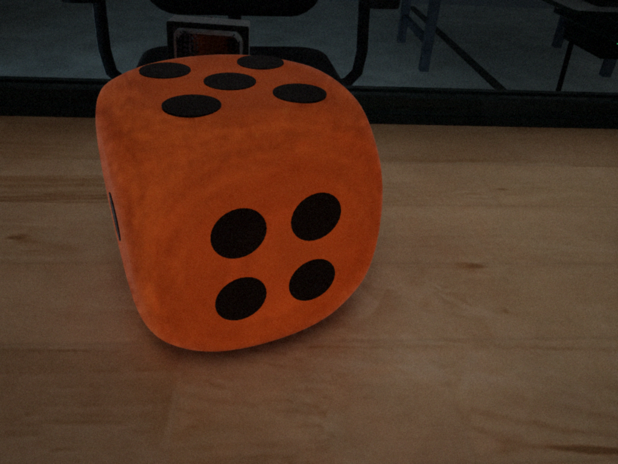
The point at (x=127, y=223) appears at a camera distance of 5.5 inches.
Ranking the large orange die at (x=278, y=185) and the point at (x=355, y=353) by depth, the farther comes out as the point at (x=355, y=353).
The point at (x=258, y=142) appears at a camera distance of 5.3 inches.
In the depth comparison of the point at (x=64, y=334) and the point at (x=408, y=96), the closer one is the point at (x=64, y=334).
From the lens, the point at (x=442, y=105) is about 13.6 inches away.
